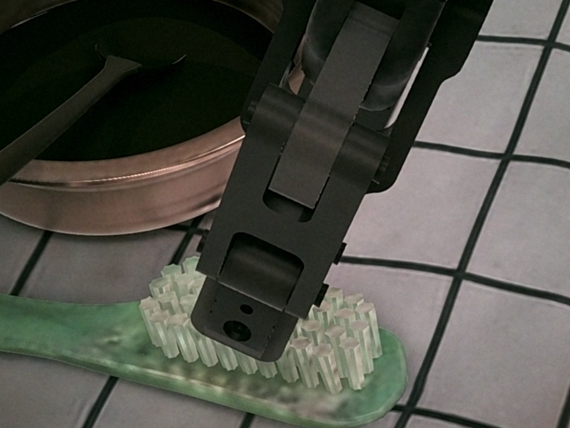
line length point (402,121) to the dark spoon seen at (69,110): 17.1 cm
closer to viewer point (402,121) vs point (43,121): Point (402,121)
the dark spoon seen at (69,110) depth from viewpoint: 58.0 cm
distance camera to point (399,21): 39.7 cm
